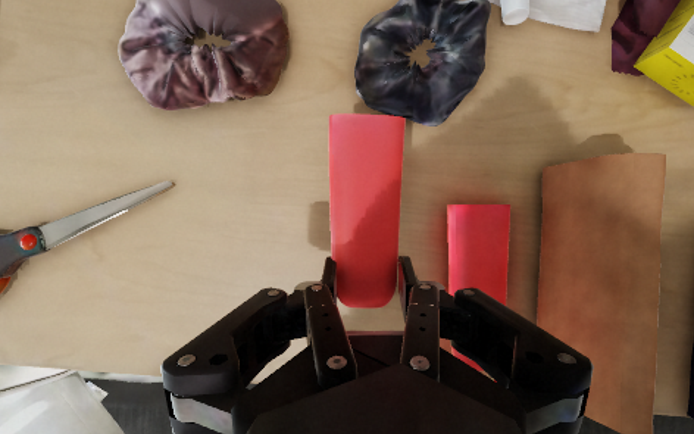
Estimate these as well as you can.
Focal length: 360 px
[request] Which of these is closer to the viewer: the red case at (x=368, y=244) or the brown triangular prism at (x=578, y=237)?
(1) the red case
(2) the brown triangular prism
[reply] 1
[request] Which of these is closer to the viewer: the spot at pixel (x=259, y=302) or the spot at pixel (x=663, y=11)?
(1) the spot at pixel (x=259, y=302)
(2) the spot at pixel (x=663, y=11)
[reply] 1
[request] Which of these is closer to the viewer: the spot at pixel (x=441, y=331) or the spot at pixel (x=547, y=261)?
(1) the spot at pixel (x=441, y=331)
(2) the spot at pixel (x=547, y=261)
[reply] 1
